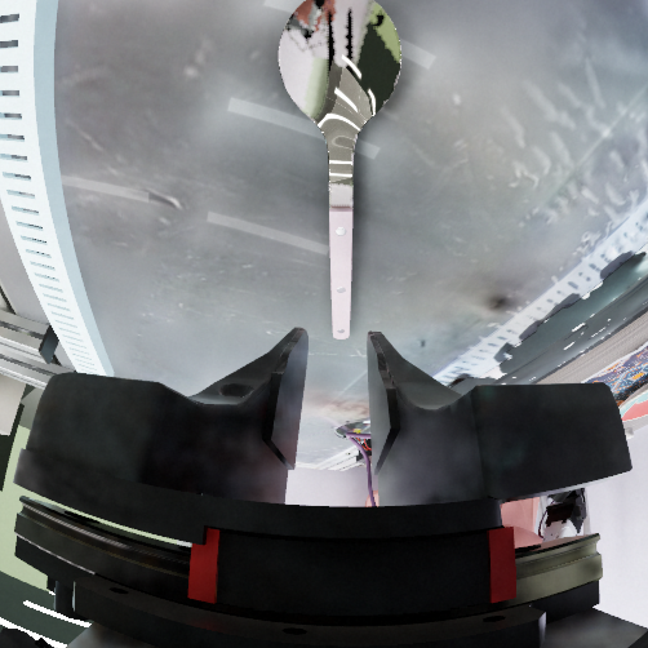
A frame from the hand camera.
Still short of the spoon located at (x=336, y=92) after the jaws advance 40 millimetres straight ahead?
yes
How far left or right of the fingertips is pixel (x=559, y=284)? Don't use digits.
right: one hundred fifty-six millimetres
Looking at the image, is pixel (x=132, y=109) situated on the gripper's left or right?
left
Let me know the depth of pixel (x=132, y=109). Don't use digits.
one hundred twelve millimetres
Figure out whether pixel (x=244, y=337) lies left or right of the hand.
left
please estimate depth for pixel (x=559, y=284)
Don't use digits.
two hundred three millimetres
Along the approach axis, how far is pixel (x=244, y=337) ahead of the jaws? Don't use digits.
fifty-nine millimetres
